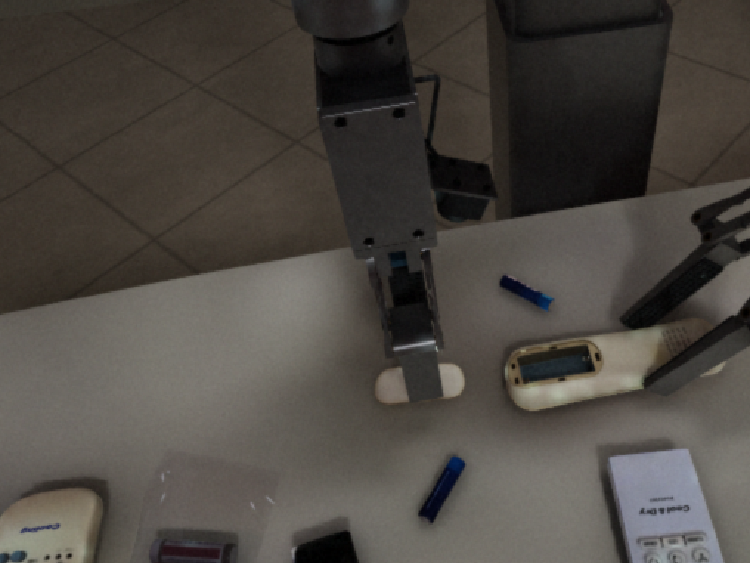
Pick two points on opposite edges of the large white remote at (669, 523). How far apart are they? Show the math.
True size ≈ 4.9 cm
Edge pixels: (623, 534), (708, 515)
Size in pixels = √((708 - 623)² + (534 - 515)²) = 87 px
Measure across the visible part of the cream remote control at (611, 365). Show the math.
True size ≈ 4.1 cm
Edge pixels: (606, 334), (616, 392)
Size in pixels = √((616 - 606)² + (392 - 334)²) = 59 px
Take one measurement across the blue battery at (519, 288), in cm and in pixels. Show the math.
True size ≈ 4.4 cm
Edge pixels: (501, 279), (553, 306)
Size in pixels = √((553 - 501)² + (306 - 279)²) = 59 px
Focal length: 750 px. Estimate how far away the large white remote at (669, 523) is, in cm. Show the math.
Distance from the camera = focal length · true size / size in pixels = 750 · 4.9 / 87 = 42.2 cm
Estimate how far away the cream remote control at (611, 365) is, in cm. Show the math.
Distance from the camera = focal length · true size / size in pixels = 750 · 4.1 / 59 = 52.1 cm
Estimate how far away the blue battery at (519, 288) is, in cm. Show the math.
Distance from the camera = focal length · true size / size in pixels = 750 · 4.4 / 59 = 55.9 cm
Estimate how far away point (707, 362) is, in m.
0.461
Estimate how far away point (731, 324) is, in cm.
43.9
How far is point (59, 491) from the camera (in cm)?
46.3
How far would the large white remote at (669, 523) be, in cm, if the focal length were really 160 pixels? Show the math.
Distance from the camera = focal length · true size / size in pixels = 160 · 4.9 / 87 = 9.0 cm
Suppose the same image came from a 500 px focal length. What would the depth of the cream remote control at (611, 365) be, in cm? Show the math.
Distance from the camera = focal length · true size / size in pixels = 500 · 4.1 / 59 = 34.7 cm
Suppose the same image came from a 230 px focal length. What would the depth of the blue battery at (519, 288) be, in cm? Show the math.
Distance from the camera = focal length · true size / size in pixels = 230 · 4.4 / 59 = 17.2 cm
